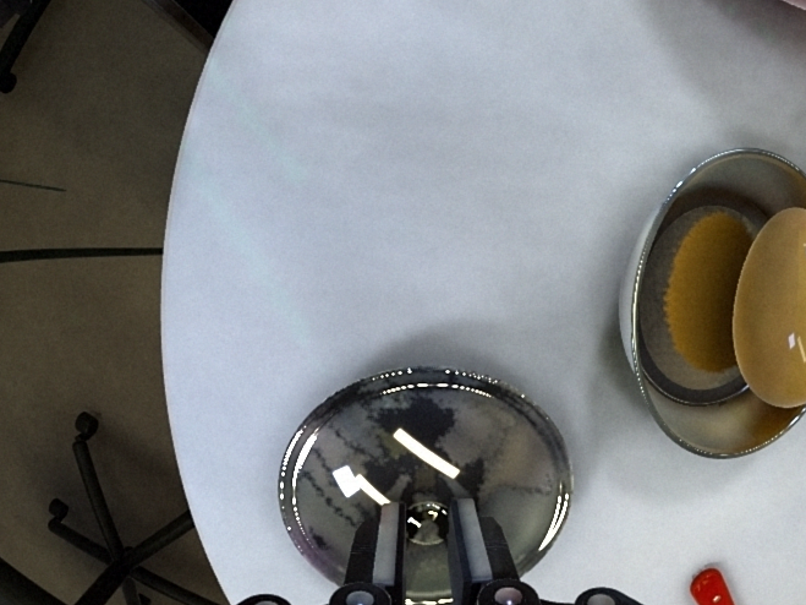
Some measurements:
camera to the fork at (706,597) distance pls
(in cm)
About 14.4 cm.
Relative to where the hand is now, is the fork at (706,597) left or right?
Right.
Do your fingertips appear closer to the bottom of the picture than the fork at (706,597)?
No.
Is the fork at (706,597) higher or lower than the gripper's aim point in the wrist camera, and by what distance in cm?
Down: 7.5 cm.
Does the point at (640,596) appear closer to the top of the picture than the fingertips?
No.
